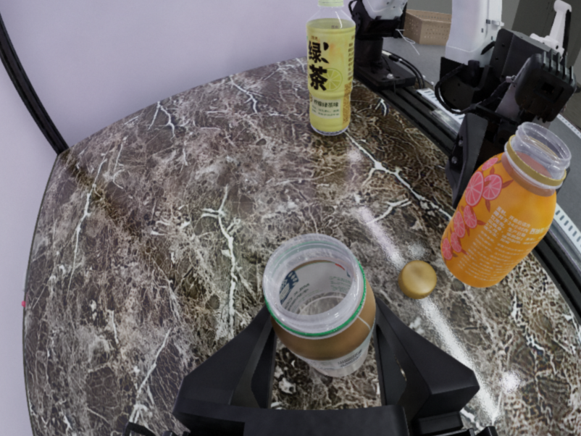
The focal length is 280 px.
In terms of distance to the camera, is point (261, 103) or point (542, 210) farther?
point (261, 103)

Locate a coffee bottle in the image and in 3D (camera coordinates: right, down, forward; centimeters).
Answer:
[343,308], at (1.8, 3.1, 9.0)

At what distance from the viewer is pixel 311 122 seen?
40.1cm

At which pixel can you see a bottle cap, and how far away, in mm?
(416,277), 250 mm

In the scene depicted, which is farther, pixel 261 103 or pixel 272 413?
pixel 261 103

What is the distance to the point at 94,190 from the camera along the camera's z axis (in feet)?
1.314

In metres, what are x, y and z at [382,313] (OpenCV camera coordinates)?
(0.042, 0.045, 0.119)

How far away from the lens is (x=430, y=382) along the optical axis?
6.6 centimetres

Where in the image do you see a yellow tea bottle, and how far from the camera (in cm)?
[335,93], 33.8 cm

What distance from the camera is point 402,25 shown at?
0.642 m

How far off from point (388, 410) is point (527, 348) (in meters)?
0.271

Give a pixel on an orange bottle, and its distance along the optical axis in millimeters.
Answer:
(528, 166), 100 millimeters

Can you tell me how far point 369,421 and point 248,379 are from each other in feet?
0.147

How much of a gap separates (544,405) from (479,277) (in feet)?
0.671

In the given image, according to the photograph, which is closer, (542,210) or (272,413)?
(272,413)

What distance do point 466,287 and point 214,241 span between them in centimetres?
28.8

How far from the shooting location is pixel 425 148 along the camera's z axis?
1.227 ft

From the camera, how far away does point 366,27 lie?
403 millimetres

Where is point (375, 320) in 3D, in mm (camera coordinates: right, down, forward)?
(44, 54, 132)

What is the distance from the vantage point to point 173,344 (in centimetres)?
24.7

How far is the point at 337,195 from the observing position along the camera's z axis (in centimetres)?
33.5
